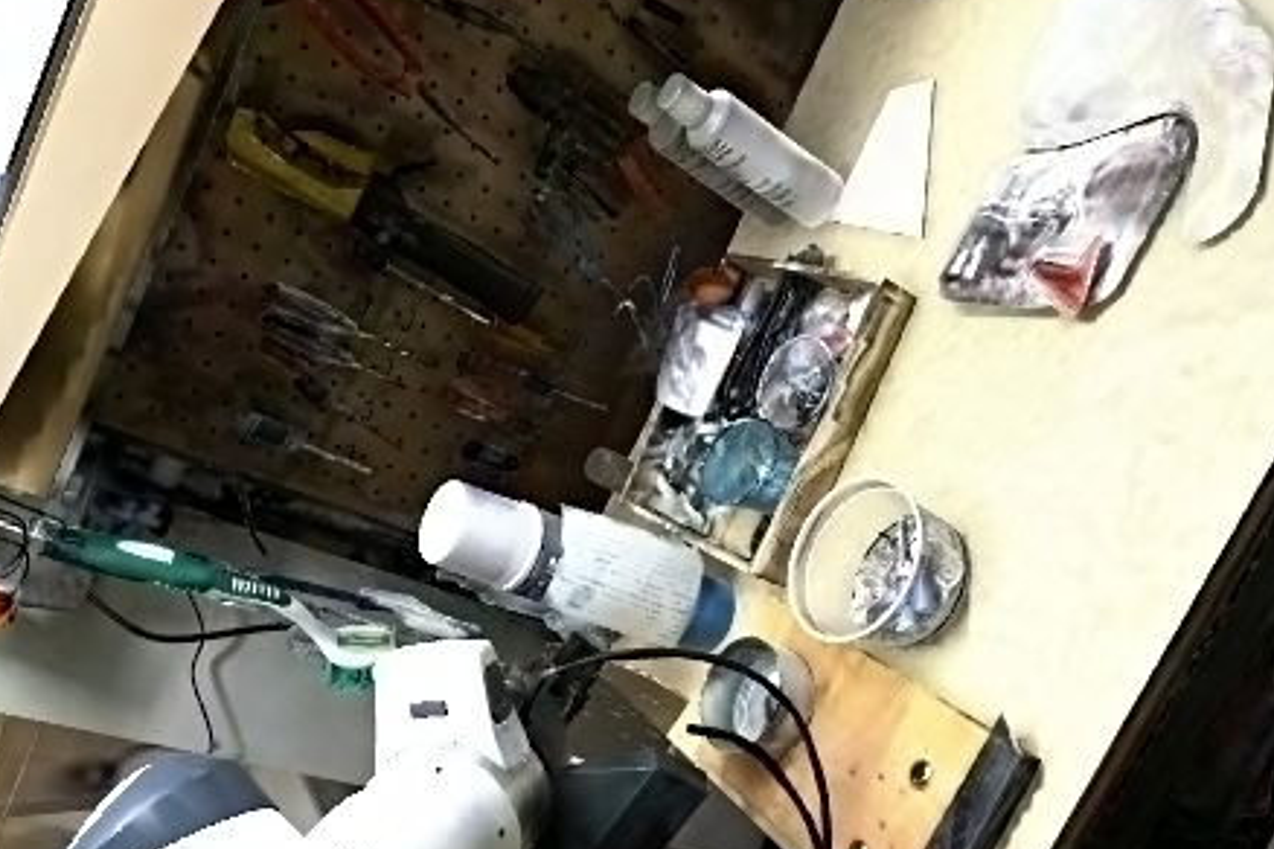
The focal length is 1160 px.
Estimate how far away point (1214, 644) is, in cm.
65.8
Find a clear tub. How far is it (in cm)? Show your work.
Position in the image: (839, 588)
Endpoints: (805, 517), (942, 630)
Size in the image = sqrt((942 - 805)^2 + (630 - 517)^2) = 178 px
True size: about 12.2 cm
Distance from the camera = focal length * true size / size in the image = 1160 * 12.2 / 178 = 79.5 cm
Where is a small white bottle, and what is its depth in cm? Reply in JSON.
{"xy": [716, 120], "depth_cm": 89.7}
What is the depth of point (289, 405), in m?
0.982
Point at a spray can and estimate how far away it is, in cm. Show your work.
Position in the image: (597, 556)
Endpoints: (611, 630), (646, 532)
Size in the image = sqrt((646 - 611)^2 + (630 - 532)^2) = 104 px
True size: about 8.0 cm
Distance from the camera = focal length * true size / size in the image = 1160 * 8.0 / 104 = 89.2 cm
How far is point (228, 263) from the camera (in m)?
0.916
